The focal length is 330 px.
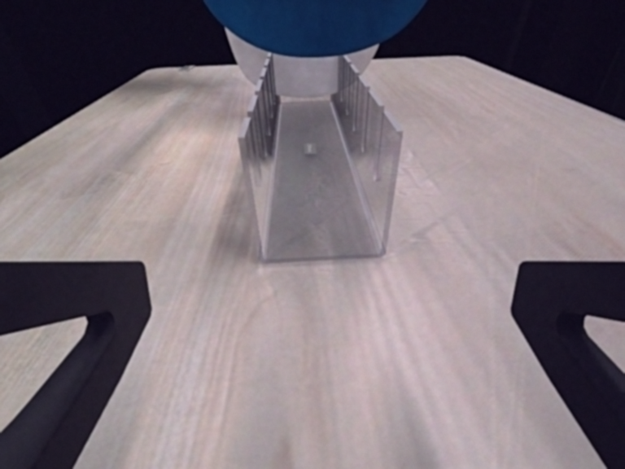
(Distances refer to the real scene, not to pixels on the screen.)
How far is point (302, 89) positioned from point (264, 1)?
0.161 metres

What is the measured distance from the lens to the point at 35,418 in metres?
0.053

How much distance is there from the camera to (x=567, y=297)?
0.064 meters

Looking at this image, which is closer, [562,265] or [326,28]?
[562,265]

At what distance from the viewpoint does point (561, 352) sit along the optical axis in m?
0.065

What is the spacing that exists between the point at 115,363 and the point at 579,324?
95mm

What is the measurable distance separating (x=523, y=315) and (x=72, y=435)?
9.4 cm

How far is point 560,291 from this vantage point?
2.58 inches

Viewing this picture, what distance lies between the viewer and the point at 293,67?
0.315 meters

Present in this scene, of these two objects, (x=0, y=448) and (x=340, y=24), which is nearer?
(x=0, y=448)

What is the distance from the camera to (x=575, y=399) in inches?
2.44

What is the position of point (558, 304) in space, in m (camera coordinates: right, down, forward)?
(0.049, 0.014, 0.066)

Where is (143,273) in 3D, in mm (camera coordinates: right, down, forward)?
(-40, 9, 78)

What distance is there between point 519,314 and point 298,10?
0.170 meters

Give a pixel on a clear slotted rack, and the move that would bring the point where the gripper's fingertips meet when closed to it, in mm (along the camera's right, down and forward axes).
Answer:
(305, 185), offset (-10, -48, 155)

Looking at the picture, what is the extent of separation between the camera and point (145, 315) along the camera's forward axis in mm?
79

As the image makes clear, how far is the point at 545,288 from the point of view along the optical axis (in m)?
0.070

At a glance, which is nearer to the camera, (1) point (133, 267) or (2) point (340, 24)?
(1) point (133, 267)
